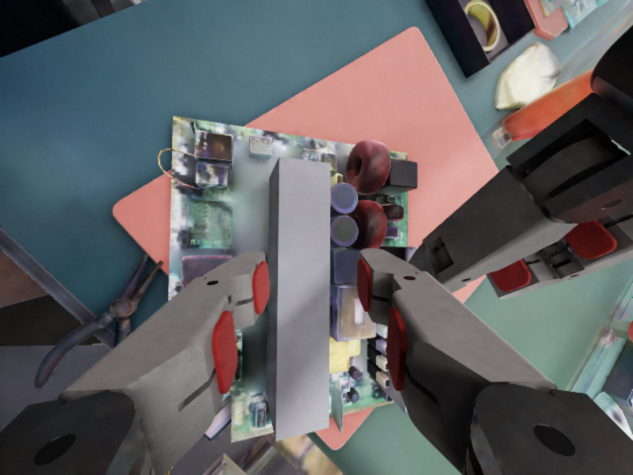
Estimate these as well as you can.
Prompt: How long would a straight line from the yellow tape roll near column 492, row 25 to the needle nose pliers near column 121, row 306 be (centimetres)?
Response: 66.2 cm

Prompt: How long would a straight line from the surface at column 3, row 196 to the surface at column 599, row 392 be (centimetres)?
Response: 98.4 cm

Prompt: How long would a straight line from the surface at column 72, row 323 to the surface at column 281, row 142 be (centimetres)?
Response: 71.8 cm

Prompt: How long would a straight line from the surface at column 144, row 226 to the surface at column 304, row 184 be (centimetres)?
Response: 16.6 cm

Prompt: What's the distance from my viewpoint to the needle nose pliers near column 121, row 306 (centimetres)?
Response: 22.3 cm

